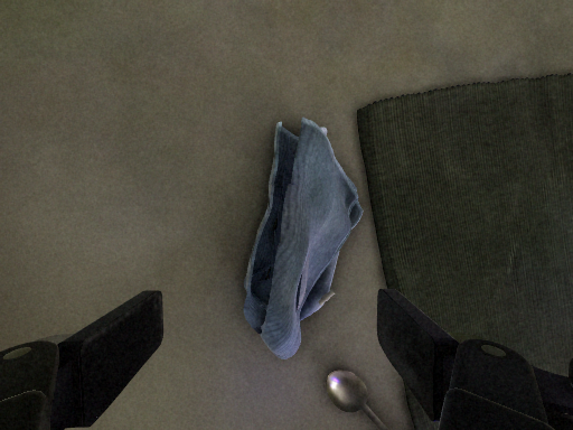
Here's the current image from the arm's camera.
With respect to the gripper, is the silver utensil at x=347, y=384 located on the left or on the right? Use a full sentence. Measured against the claw, the silver utensil at x=347, y=384 lies right.
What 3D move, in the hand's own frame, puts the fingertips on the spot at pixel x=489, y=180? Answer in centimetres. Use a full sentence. The fingertips will meet the spot at pixel x=489, y=180 after a gripper-frame move of 20.8 centimetres right, 6.6 centimetres up and 13.1 centimetres forward.
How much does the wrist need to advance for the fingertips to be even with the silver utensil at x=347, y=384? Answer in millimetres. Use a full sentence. The approach-axis offset between the TCP and the silver utensil at x=347, y=384 is 101 millimetres.
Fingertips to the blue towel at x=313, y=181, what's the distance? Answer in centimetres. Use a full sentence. Measured at the fingertips, my distance to the blue towel at x=313, y=181 is 9.1 centimetres.
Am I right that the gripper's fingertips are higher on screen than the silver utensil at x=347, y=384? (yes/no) Yes.
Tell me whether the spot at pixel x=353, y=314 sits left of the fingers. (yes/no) No
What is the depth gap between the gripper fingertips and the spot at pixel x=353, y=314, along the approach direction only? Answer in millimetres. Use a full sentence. Along the tool axis, the spot at pixel x=353, y=314 sits beyond the tool tip by 107 millimetres.
